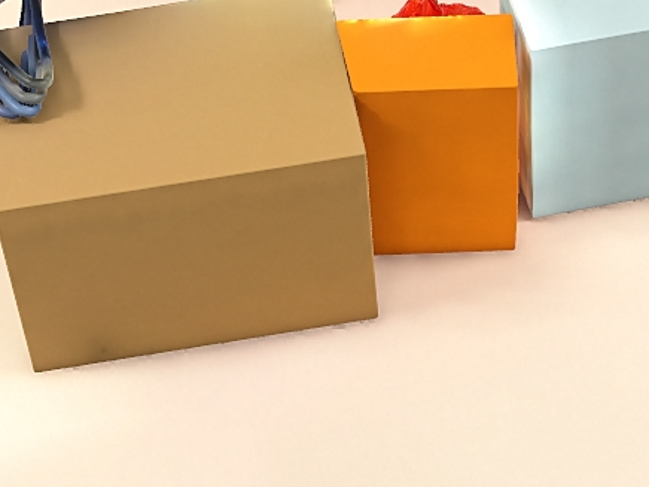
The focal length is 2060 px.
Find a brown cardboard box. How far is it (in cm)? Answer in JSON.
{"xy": [215, 231], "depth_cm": 226.0}
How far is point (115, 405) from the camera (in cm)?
233.2
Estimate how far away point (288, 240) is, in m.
2.29
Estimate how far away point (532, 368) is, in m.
2.33
